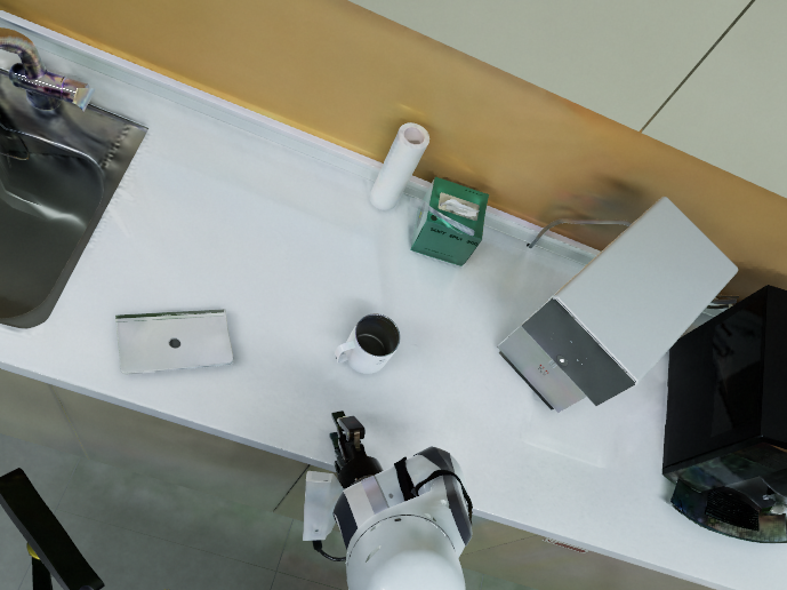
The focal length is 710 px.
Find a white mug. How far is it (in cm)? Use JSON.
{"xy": [375, 343], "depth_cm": 133.5}
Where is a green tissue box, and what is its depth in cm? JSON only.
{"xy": [441, 225], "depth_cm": 136.0}
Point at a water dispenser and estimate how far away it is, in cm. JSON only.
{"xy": [631, 300], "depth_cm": 108.8}
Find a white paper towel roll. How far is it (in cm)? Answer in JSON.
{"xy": [388, 181], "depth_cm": 137.7}
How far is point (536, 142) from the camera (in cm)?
132.1
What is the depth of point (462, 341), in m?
1.410
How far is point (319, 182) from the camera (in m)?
1.441
